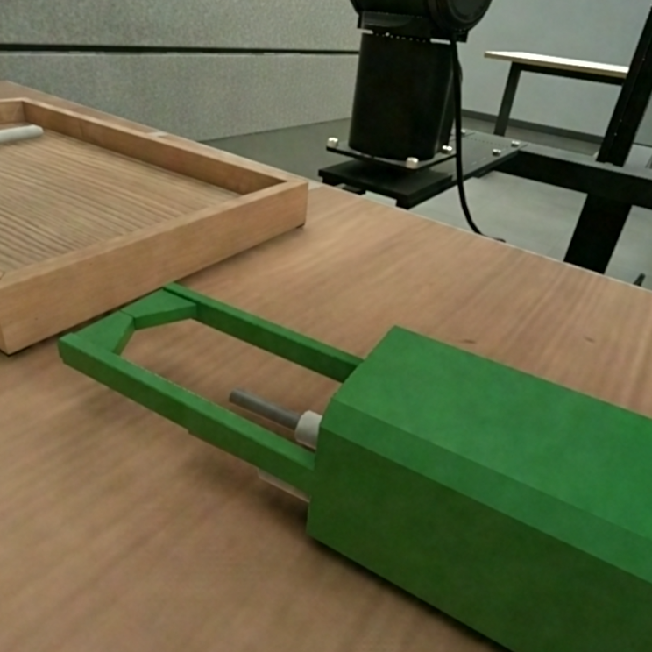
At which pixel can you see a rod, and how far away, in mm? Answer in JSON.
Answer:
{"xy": [24, 134], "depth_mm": 322}

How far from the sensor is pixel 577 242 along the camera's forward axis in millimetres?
737

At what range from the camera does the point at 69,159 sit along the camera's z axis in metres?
0.301

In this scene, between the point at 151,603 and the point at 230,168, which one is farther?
the point at 230,168

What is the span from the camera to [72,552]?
0.360 ft

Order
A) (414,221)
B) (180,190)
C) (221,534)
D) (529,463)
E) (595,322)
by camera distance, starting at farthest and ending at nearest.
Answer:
(414,221)
(180,190)
(595,322)
(221,534)
(529,463)

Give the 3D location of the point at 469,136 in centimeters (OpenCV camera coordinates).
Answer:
(18.2, -24.2, 62.3)

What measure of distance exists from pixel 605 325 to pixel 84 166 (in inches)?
11.45

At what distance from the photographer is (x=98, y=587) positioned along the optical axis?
10.4 centimetres

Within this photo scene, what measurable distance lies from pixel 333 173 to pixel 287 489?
1.054ft

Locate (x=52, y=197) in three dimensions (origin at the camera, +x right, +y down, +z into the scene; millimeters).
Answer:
(-136, -64, 248)

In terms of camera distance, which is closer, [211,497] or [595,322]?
[211,497]

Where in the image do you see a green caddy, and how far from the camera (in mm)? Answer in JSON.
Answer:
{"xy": [489, 508], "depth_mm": 84}

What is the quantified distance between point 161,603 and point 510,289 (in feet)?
0.626

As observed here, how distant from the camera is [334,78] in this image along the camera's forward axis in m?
1.007

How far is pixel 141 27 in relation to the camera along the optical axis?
0.648 metres

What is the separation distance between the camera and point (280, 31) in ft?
2.772

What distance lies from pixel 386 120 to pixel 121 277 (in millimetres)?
253

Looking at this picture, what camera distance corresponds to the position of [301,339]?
14.0 centimetres
